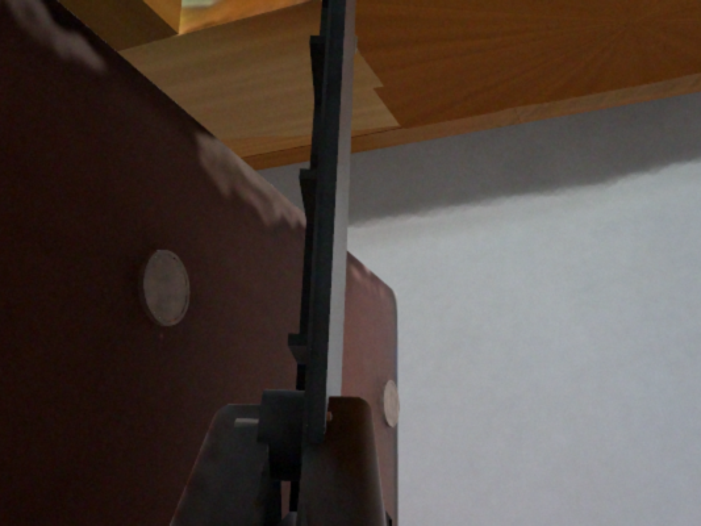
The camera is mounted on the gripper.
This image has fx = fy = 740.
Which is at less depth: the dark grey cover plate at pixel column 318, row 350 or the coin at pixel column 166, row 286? dark grey cover plate
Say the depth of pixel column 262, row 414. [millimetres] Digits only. 70
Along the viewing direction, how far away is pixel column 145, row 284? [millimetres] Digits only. 188
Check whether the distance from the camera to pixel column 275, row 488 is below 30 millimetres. nope
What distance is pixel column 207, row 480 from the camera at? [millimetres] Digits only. 62
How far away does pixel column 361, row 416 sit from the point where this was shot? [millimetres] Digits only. 73
